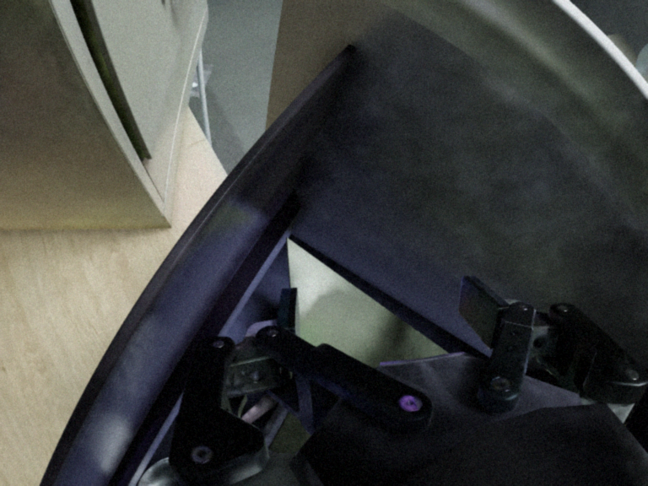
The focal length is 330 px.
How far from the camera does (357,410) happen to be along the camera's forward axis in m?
0.079

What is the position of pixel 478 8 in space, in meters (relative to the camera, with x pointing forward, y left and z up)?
(0.074, -0.046, 0.070)

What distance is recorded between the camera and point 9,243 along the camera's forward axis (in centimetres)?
29.5

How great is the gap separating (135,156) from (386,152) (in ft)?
0.624

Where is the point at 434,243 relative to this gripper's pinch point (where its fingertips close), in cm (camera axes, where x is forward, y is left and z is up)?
(2.7, -4.1, 2.5)

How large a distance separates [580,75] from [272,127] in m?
0.097

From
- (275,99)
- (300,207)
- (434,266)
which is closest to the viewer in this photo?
(275,99)

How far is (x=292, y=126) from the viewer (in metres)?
0.101

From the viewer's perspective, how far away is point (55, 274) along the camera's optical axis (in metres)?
0.305

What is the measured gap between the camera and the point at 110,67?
0.461 feet

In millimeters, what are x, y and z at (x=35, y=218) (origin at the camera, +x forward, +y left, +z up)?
(280, 332, 28)

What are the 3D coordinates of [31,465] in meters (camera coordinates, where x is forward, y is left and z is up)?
(0.226, 0.359, -0.273)

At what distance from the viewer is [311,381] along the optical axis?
0.298ft

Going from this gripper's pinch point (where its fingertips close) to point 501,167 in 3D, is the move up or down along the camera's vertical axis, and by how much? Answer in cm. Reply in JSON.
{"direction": "up", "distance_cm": 5.7}

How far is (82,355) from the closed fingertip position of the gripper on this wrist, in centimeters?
33.8

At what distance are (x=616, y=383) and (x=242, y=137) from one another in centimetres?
149.0

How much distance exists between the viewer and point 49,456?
238 mm

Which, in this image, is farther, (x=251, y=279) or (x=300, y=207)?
(x=300, y=207)

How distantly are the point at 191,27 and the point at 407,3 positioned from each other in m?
0.389

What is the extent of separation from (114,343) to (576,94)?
0.492 ft

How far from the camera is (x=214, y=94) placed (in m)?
1.430

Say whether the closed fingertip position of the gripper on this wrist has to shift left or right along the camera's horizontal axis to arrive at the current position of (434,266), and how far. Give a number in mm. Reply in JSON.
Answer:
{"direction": "right", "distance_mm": 50}

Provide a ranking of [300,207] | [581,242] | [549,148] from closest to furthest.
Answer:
[549,148]
[581,242]
[300,207]

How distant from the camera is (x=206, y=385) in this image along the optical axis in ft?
0.278

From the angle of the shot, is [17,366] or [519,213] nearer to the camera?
[519,213]

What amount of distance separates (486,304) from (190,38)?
445mm

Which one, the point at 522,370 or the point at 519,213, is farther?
the point at 519,213
